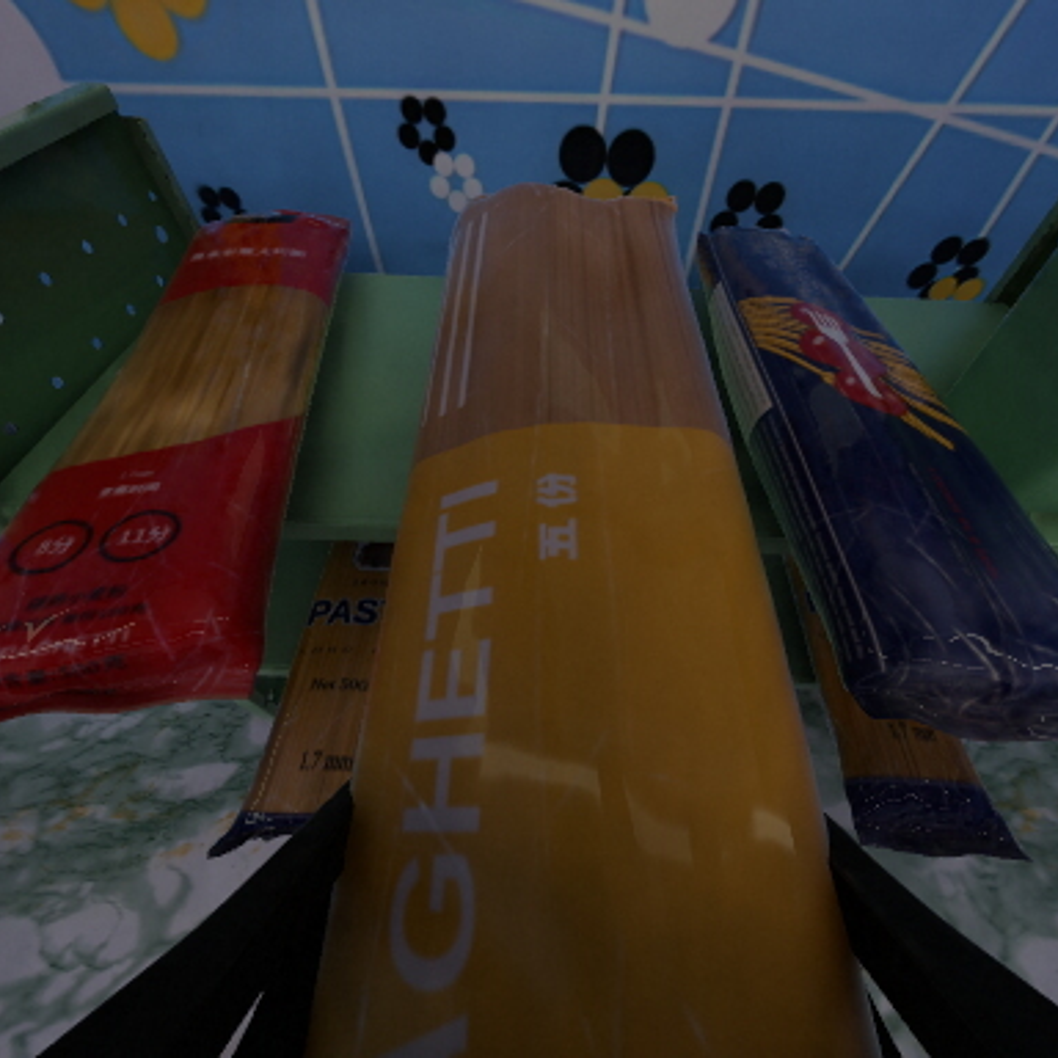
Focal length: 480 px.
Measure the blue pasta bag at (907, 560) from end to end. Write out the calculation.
Physical size ≈ 23.2 cm
Edge pixels: (700, 276), (1038, 740)
Apparent size = √((1038 − 700)² + (740 − 276)²) = 574 px
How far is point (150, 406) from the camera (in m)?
0.18
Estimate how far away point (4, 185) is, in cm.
18.8
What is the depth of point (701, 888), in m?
0.06
